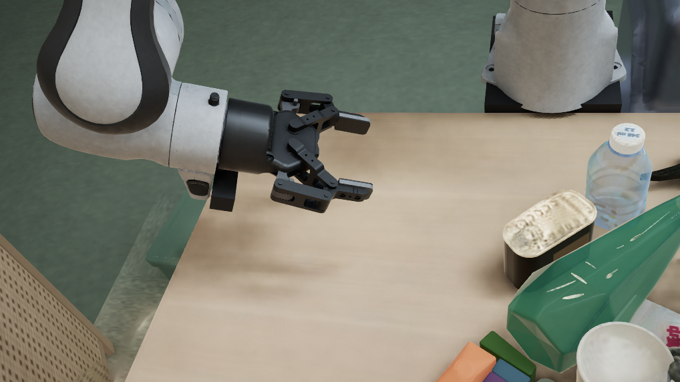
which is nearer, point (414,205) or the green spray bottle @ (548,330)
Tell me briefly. The nearer one is the green spray bottle @ (548,330).
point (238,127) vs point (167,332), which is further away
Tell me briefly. Farther: point (167,332)
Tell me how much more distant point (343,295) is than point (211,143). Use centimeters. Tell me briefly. by 9.4 centimeters
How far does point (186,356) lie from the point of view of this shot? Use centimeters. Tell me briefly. The depth is 68.0 centimeters.
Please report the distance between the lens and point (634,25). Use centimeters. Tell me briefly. Somewhere near 98.7 centimeters.
